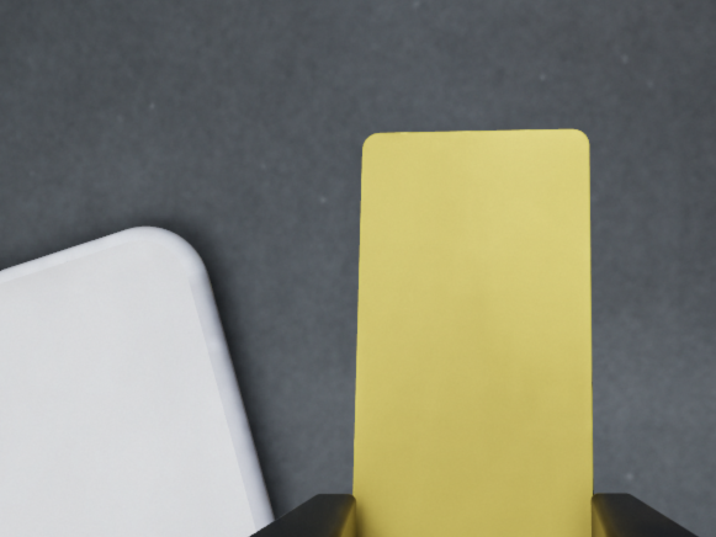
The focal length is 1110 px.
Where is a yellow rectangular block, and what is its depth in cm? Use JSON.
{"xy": [462, 488], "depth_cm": 11.3}
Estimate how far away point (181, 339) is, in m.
0.231
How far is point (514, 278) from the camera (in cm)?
11.8
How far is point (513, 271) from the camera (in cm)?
11.8
